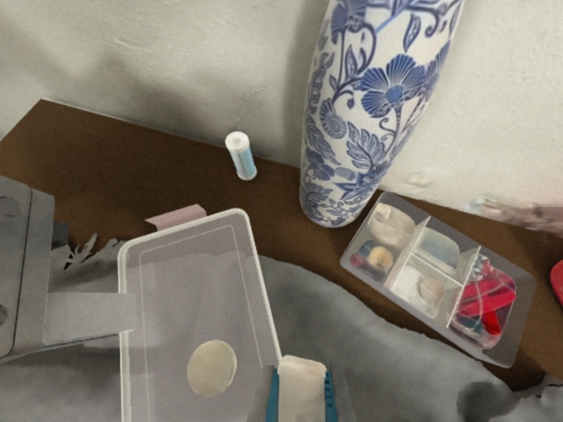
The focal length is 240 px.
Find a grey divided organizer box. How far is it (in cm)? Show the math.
Location: (422, 220)
Edges: (421, 320), (470, 238)
Size in pixels = sqrt((470 - 421)^2 + (320 - 238)^2) = 96 px
Actual size: about 9.6 cm
Distance = focal length * actual size / size in pixels = 240 * 9.6 / 96 = 24.0 cm
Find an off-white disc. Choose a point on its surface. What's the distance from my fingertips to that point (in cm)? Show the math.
Where the fingertips would meet: at (302, 387), depth: about 11.8 cm
Off-white disc: at (201, 367), depth: about 14.2 cm
Forward = object depth - fingertip depth = 14.2 - 11.8 = 2.4 cm
Right of the fingertips: about -5.9 cm
Down from the fingertips: about 0.5 cm
Distance = sqrt(forward^2 + right^2 + down^2) = sqrt(2.4^2 + (-5.9)^2 + 0.5^2) = 6.4 cm
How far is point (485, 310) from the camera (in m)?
0.221
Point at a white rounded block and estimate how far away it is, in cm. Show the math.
Location: (301, 415)
Edges: (279, 397), (324, 397)
Size in pixels = 324 - 279 = 45 px
Actual size: about 2.0 cm
Distance = focal length * actual size / size in pixels = 240 * 2.0 / 45 = 10.7 cm
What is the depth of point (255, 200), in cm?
28.5
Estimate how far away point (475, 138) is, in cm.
20.6
